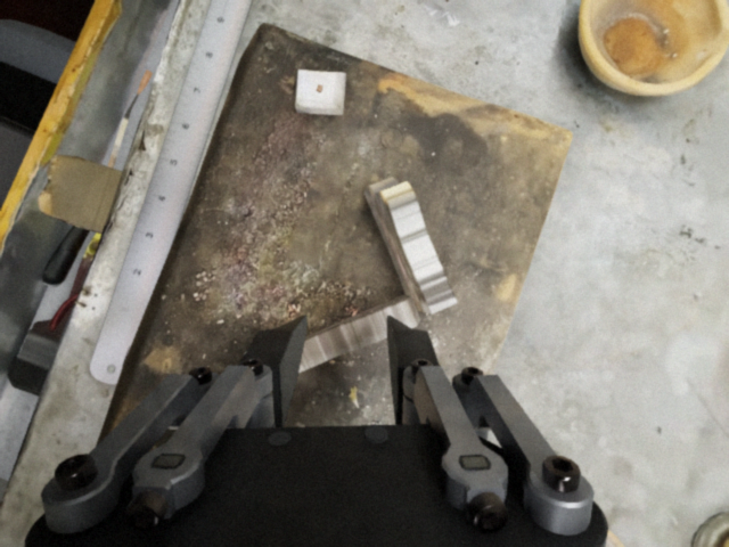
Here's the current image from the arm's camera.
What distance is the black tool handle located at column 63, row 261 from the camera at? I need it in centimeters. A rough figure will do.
49 centimeters
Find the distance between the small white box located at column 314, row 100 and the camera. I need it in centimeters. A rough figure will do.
27 centimeters
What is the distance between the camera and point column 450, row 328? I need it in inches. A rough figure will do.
11 inches
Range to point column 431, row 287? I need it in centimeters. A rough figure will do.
23 centimeters
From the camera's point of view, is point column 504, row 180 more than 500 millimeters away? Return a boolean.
false
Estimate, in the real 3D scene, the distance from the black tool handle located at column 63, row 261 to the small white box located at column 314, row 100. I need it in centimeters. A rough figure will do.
38 centimeters
